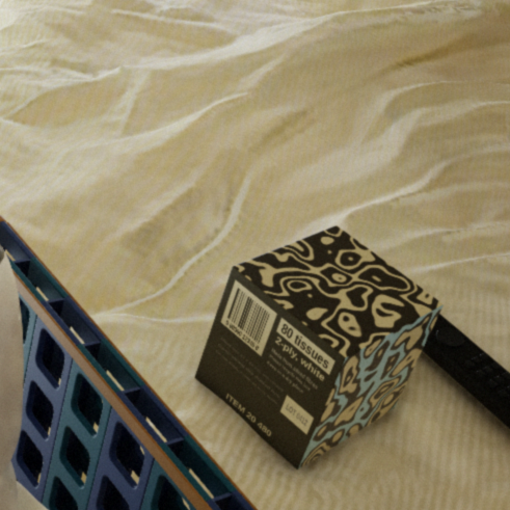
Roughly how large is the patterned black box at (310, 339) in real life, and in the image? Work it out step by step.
Real size ≈ 16.8 cm
Endpoints: (248, 424), (375, 253)
Size in the image = √((375 − 248)² + (424 − 253)²) = 213 px
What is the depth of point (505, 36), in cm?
151.8
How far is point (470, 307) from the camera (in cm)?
101.5
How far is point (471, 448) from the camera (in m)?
0.874
